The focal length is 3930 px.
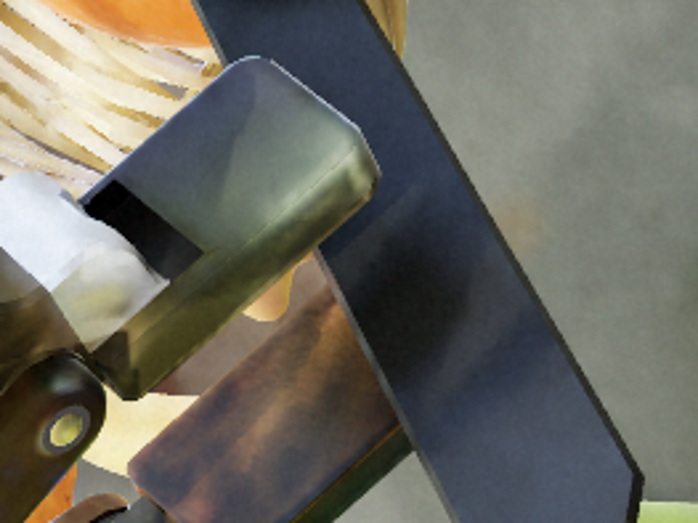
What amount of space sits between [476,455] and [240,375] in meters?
0.04

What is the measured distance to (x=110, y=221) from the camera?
420 mm

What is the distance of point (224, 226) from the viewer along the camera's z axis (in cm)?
40.8

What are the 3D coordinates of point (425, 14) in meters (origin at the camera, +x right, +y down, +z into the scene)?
(0.011, -0.035, 0.561)

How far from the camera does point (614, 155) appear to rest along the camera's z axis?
1.792ft

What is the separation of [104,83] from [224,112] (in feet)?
0.41

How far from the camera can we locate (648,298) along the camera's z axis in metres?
0.56

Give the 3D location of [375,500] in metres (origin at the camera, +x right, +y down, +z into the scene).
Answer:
(0.004, 0.039, 0.637)

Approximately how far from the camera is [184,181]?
413 mm

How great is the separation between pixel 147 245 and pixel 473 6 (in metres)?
0.14

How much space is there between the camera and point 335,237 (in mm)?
434

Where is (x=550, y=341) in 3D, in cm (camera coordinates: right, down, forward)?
(2.1, 0.8, 41.6)

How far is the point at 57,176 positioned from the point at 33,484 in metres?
0.14

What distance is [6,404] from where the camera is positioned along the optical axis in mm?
395

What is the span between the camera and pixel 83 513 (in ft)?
1.46

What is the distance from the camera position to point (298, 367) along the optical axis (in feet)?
1.46
